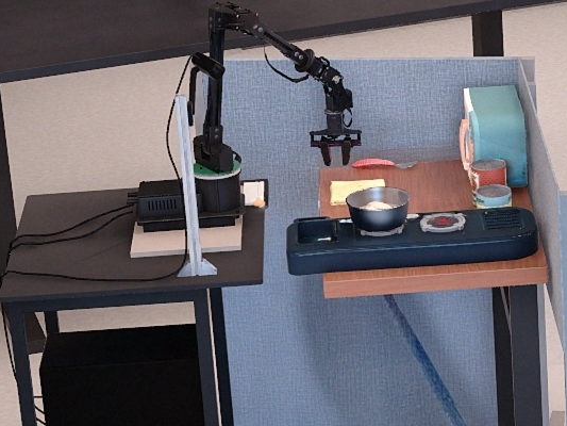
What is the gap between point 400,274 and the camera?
4350 millimetres

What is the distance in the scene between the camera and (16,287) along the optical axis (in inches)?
175.01

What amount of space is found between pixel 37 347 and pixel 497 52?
1413mm

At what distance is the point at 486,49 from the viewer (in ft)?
20.689

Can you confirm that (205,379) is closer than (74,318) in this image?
Yes

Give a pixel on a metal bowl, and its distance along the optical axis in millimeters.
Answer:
[362, 215], 4399 millimeters

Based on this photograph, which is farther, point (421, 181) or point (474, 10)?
point (474, 10)

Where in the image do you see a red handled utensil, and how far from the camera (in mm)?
[403,165], 4873 mm

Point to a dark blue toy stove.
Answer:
(337, 235)

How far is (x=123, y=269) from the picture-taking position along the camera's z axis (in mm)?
4484

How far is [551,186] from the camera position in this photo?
4232 mm

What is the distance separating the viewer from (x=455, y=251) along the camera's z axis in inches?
171.74

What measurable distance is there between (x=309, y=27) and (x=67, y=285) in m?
1.545

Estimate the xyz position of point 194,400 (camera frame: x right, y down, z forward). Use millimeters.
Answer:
(-167, 352, 4602)

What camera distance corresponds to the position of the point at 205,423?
4.505 meters

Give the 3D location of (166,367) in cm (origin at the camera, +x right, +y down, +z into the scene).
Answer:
(-21.8, 28.8, 457.8)

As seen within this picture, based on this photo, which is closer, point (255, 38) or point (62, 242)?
point (62, 242)

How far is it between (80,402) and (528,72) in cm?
109.3

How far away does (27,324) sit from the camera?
19.775ft

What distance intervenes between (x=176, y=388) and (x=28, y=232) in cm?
42.2
